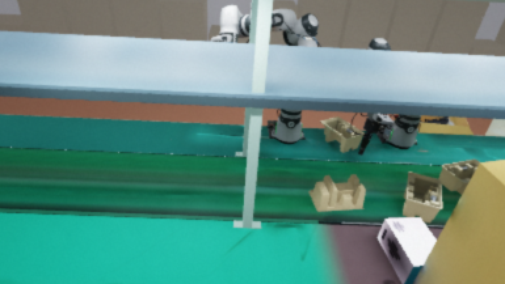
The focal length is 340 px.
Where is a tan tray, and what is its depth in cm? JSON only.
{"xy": [419, 191], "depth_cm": 164.0}
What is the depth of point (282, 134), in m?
1.922
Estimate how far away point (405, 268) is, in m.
1.191
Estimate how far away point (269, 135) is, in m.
2.010
